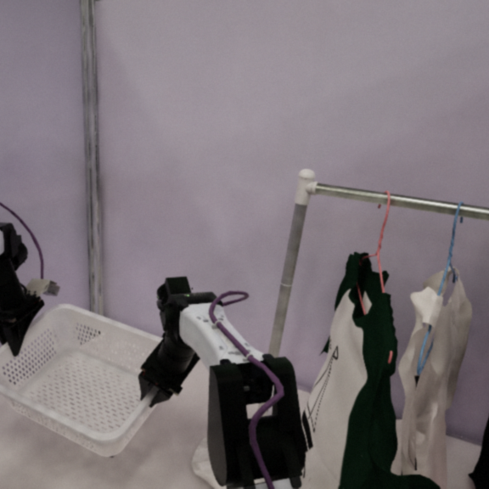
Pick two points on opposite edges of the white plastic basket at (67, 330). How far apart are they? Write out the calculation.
Actual size ~ 25.5 cm
Opposite edges: (46, 426), (103, 316)
Apparent size = sqrt((103 - 46)**2 + (426 - 316)**2) = 124 px
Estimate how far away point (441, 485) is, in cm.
75.7
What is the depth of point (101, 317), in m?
1.094
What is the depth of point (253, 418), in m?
0.475
